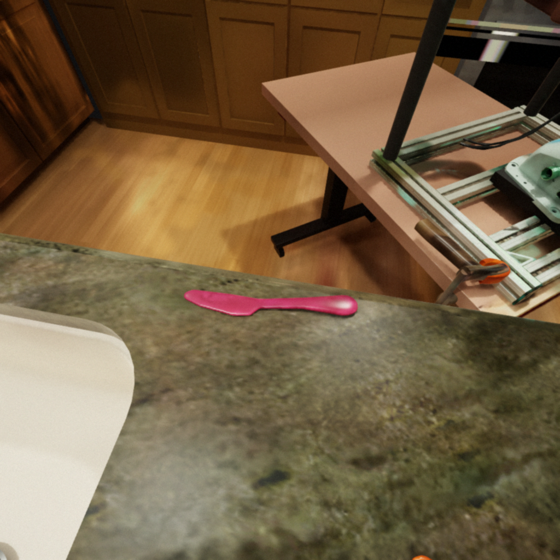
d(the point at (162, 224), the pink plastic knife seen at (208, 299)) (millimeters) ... 1430
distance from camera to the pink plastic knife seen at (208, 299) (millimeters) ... 305
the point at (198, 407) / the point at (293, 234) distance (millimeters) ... 1220
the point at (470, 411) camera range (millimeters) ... 256
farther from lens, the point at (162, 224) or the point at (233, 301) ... point at (162, 224)
